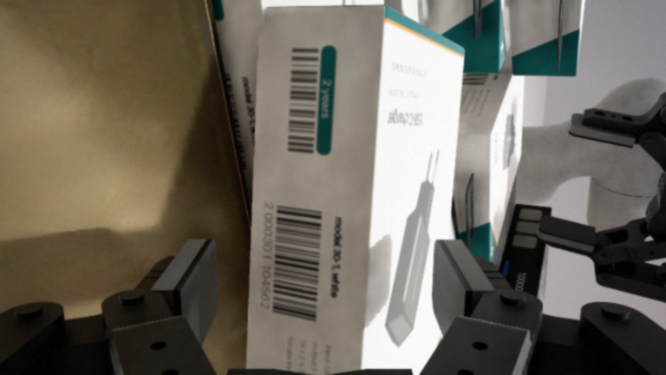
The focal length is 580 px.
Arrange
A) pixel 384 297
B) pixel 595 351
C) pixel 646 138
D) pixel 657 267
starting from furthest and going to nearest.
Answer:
pixel 657 267
pixel 646 138
pixel 384 297
pixel 595 351

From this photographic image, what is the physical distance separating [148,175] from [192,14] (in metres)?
0.049

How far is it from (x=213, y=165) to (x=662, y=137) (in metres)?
0.284

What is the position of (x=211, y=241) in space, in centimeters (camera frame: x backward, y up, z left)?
(-15.7, -1.5, 3.3)

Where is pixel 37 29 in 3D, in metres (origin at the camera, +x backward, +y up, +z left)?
(-0.145, 0.040, 0.074)

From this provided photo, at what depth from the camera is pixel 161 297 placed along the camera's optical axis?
120 mm

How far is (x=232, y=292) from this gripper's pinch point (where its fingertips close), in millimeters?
50

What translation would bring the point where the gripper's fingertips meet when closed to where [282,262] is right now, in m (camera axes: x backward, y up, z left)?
(-0.002, 0.003, 0.012)

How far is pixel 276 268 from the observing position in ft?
0.547

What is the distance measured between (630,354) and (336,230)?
79mm

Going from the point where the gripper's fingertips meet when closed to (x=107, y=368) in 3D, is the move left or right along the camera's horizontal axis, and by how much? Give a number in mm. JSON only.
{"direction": "left", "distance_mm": 43}

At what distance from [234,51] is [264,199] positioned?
0.044 meters

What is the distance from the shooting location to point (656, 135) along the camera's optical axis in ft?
1.125

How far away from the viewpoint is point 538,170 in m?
0.749

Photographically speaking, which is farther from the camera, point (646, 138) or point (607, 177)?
point (607, 177)

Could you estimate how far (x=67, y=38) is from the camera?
14.9cm

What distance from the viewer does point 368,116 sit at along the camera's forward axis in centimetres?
15.0

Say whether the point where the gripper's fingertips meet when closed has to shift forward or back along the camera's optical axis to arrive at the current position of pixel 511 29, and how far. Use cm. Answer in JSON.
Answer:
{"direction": "forward", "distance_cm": 16.9}

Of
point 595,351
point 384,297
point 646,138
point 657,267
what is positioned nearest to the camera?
point 595,351

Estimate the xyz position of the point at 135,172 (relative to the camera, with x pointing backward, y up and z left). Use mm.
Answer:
(-170, 4, 58)

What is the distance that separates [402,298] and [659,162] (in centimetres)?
24.3

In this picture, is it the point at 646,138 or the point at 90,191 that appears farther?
the point at 646,138

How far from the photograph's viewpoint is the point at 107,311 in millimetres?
114

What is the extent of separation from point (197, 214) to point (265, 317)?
4.0cm

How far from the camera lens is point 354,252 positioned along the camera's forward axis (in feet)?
0.512

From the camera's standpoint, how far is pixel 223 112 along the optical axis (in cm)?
17.3
